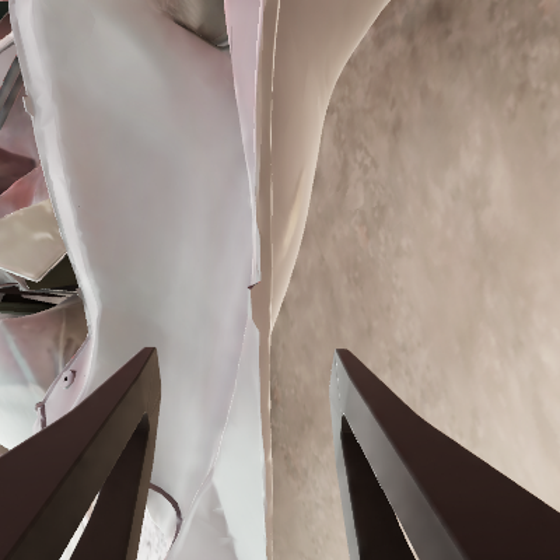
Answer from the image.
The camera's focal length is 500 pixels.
- Along the gripper's pointing direction, how far is the fingertip plane from the spot at pixel column 83, row 95, in inches? Digits only.
= 11.0
- How far away from the viewer does the spot at pixel column 234, row 538 sit, in inches? Digits only.
= 10.8
- What's the remaining forward stroke to the spot at pixel column 70, row 93, in inches? Digits only.
= 11.0
- hmm, the spot at pixel column 83, row 95... left of my hand or right?
= left
